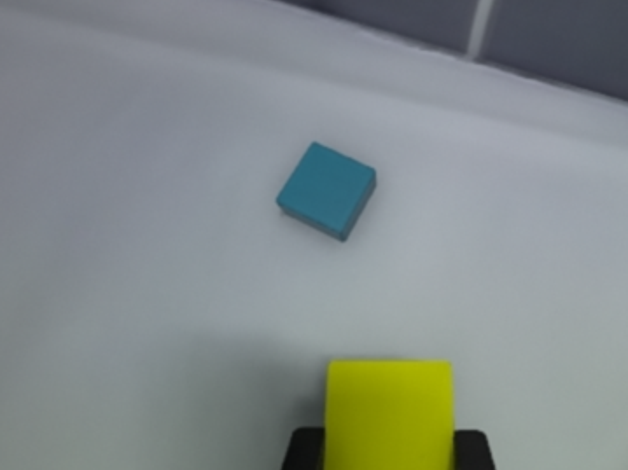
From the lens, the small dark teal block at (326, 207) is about 15.5 cm away.
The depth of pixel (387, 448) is 8.9 cm.
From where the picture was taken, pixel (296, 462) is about 8.5 cm away.
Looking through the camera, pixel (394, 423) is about 9.0 cm away.
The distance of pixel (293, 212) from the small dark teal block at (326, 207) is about 1.4 cm.
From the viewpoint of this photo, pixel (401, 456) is 8.7 cm away.
